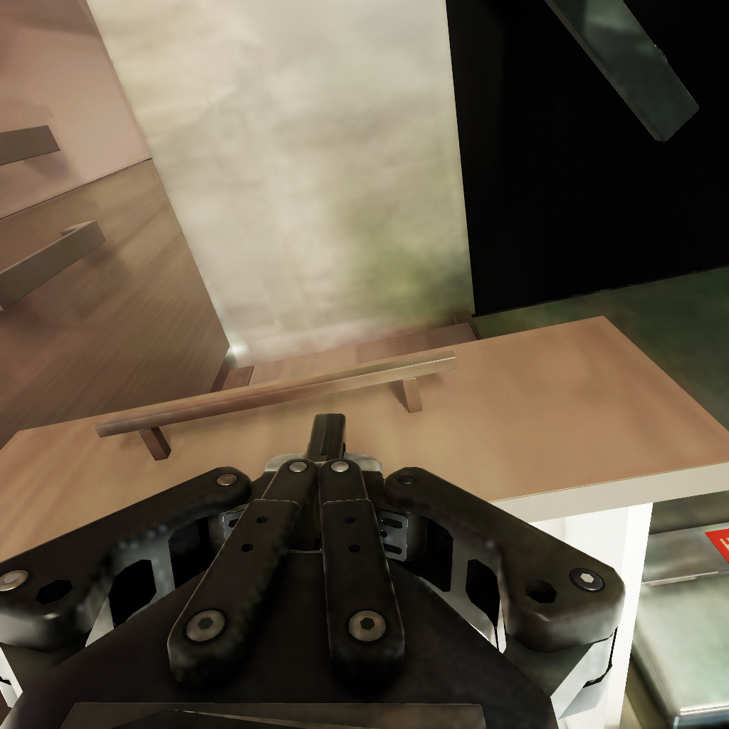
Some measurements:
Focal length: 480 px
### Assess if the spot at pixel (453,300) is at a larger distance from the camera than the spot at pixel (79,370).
yes

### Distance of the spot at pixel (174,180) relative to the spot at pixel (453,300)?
about 62.4 cm

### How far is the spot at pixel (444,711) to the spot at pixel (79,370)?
about 56.3 cm

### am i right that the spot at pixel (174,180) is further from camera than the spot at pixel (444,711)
yes

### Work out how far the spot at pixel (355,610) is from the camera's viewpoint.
about 7.8 cm

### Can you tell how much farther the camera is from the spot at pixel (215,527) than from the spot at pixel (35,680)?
about 4.9 cm

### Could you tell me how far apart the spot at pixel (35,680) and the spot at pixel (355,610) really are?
about 5.0 cm

